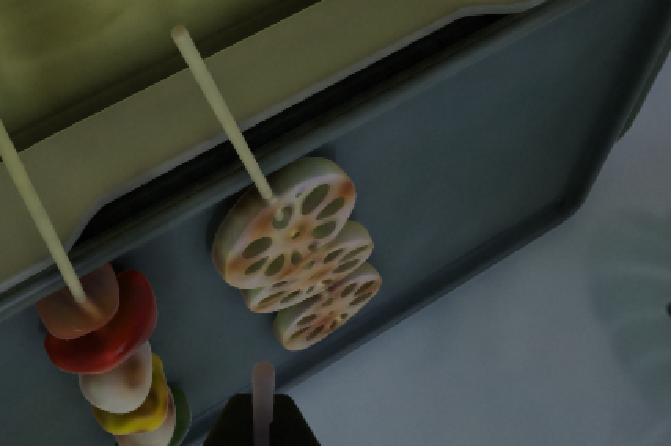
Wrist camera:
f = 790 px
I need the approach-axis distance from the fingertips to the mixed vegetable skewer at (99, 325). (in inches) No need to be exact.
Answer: 4
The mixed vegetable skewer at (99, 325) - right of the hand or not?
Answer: No
